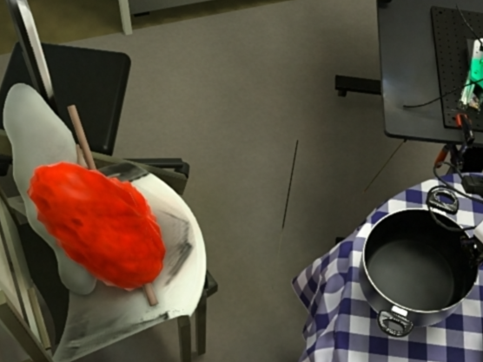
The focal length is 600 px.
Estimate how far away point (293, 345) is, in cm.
210.7
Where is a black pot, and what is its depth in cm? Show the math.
Location: (430, 258)
Edges: (393, 212), (441, 321)
Span in pixels = √((441 − 393)² + (321 − 212)²) = 119 px
Actual span ≈ 25.2 cm
Depth = focal length × actual span ÷ span in pixels = 600 × 25.2 ÷ 119 = 127.1 cm
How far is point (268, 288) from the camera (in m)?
2.19
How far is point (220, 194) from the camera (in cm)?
235.3
